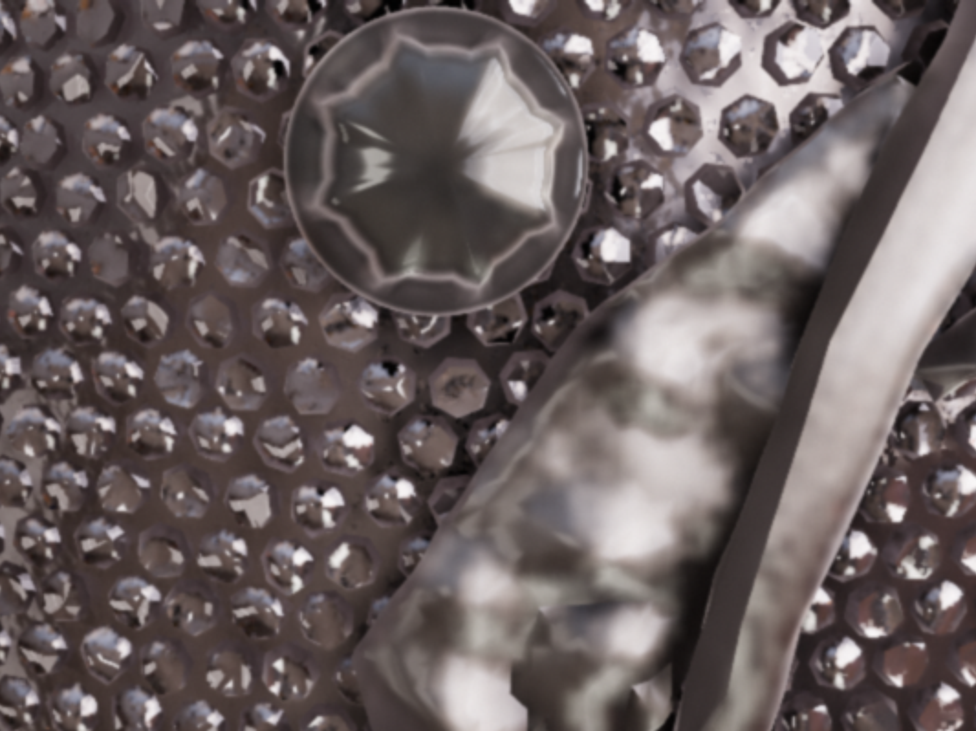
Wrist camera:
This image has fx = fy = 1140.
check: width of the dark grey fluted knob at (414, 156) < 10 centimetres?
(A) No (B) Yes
B

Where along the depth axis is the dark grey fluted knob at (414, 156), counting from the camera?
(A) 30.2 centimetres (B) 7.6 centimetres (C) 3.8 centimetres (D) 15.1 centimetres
D

